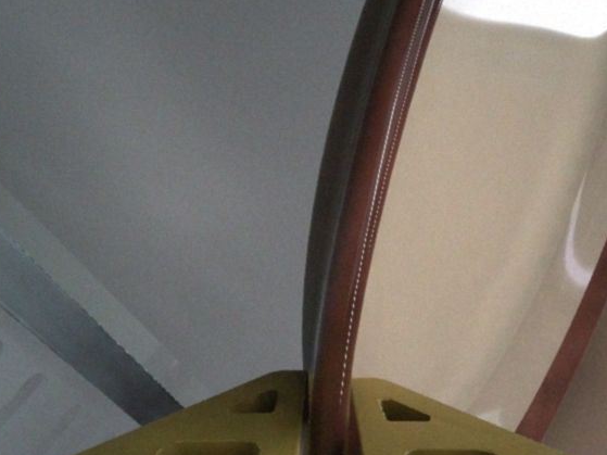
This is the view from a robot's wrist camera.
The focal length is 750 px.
Need depth of pixel (505, 430) from the camera.
0.086 m
Checking: how far is pixel (517, 210) from my camera right now?
0.189 m
What is the true 3D distance from pixel (484, 427) to pixel (421, 438)?
0.008 m
Which one's nearer, pixel (484, 427) or pixel (571, 73)?
pixel (484, 427)
